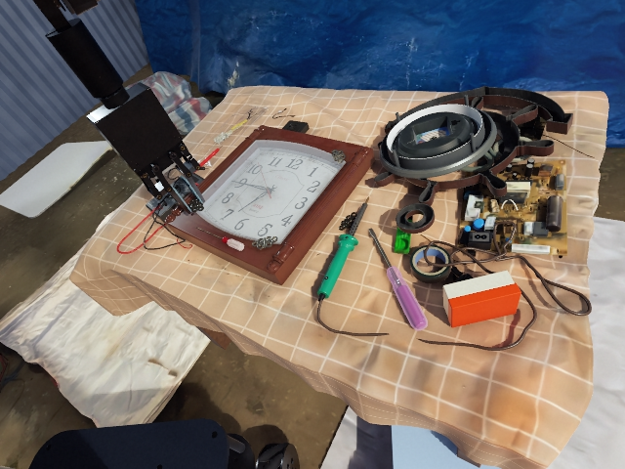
Which sits closer to the camera, the brown square wall clock seen at (296,198) or the purple screwdriver seen at (401,292), in this frame?
The purple screwdriver.
Depth check: is the spot at pixel (558,394) in front of the spot at pixel (253,333) from the camera's point of view? Yes or no?
Yes.
Give me the depth of the spot at pixel (524,25). Answer in cm.
About 132.3 cm.
